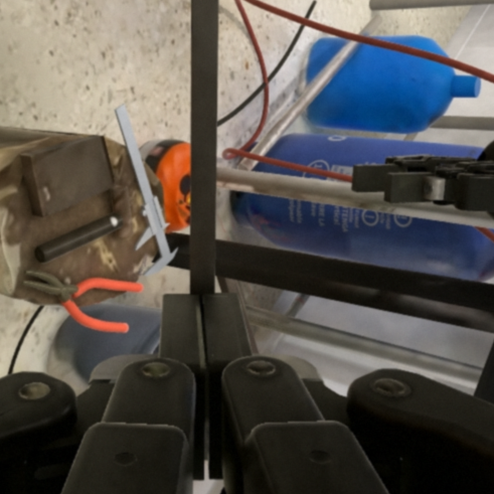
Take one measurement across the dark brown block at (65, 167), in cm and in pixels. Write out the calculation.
True size ≈ 6.7 cm
Endpoints: (59, 144), (75, 203)
Size in the image = √((75 − 59)² + (203 − 144)²) = 61 px
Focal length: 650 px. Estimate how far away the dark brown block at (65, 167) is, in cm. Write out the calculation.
Depth = focal length × true size / size in the image = 650 × 6.7 / 61 = 71.4 cm
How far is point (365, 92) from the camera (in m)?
1.744
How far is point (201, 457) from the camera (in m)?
0.112
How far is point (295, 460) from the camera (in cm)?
7.0
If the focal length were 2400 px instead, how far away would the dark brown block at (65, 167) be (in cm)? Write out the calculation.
Depth = focal length × true size / size in the image = 2400 × 6.7 / 61 = 263.6 cm
